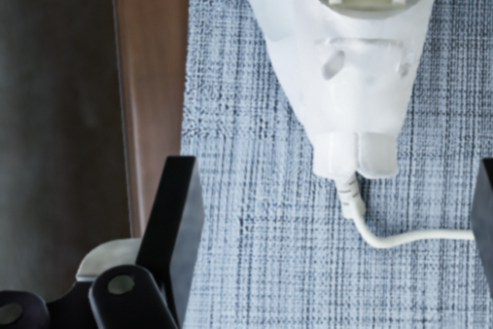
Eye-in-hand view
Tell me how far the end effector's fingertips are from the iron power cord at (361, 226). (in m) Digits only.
0.174

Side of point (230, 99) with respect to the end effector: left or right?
left

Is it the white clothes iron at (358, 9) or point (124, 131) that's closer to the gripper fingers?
white clothes iron at (358, 9)

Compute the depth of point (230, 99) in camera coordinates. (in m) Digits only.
0.353

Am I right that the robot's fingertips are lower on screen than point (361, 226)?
no

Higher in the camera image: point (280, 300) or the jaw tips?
the jaw tips

